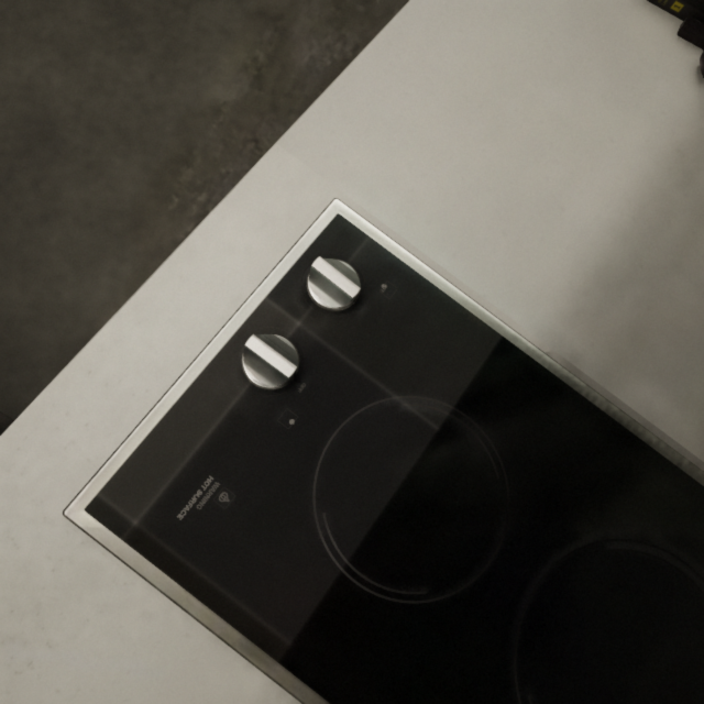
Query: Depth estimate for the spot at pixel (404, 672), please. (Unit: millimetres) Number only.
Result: 398
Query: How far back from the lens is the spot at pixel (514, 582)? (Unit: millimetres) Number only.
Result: 422
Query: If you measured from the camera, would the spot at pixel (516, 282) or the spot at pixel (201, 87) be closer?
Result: spot at pixel (516, 282)
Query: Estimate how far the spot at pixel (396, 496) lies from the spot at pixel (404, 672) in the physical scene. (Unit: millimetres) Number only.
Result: 114
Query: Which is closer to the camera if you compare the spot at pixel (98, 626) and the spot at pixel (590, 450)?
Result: spot at pixel (98, 626)
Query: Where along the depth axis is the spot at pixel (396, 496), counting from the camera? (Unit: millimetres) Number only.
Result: 425
